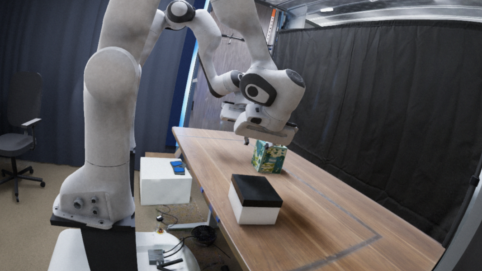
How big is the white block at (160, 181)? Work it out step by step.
True size ≈ 50.0 cm
Opposite edges: (139, 181), (192, 181)
Size in pixels = 192 − 139 = 53 px
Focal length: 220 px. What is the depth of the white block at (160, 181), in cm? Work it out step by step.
Depth = focal length × true size / size in pixels = 220 × 50.0 / 53 = 207.5 cm
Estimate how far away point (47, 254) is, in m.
1.03
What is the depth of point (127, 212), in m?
0.49
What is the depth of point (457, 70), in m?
0.50
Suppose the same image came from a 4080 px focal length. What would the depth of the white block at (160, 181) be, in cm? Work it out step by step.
Depth = focal length × true size / size in pixels = 4080 × 50.0 / 53 = 3849.1 cm
